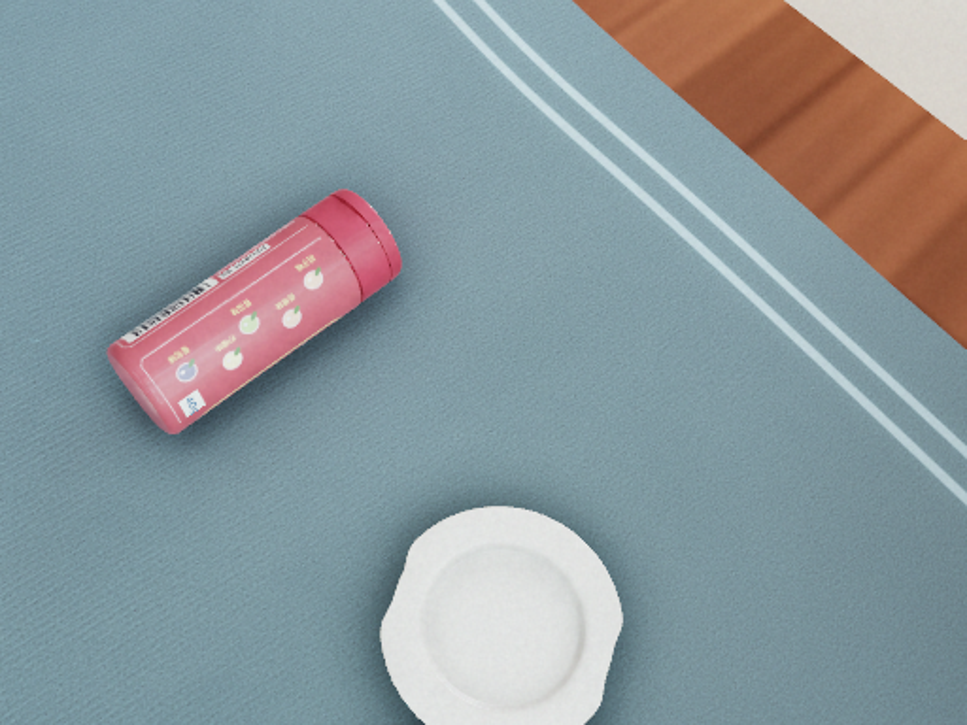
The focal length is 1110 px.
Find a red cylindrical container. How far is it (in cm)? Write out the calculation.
Location: (172, 357)
Edge pixels: (134, 396), (339, 250)
Apparent span = sqrt((339 - 134)^2 + (396 - 250)^2) = 252 px
Physical span: about 7.5 cm
Distance = focal length * physical span / apparent span = 1110 * 7.5 / 252 = 33.0 cm
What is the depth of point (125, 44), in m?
0.403
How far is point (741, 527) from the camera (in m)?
0.350
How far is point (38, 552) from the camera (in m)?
0.324
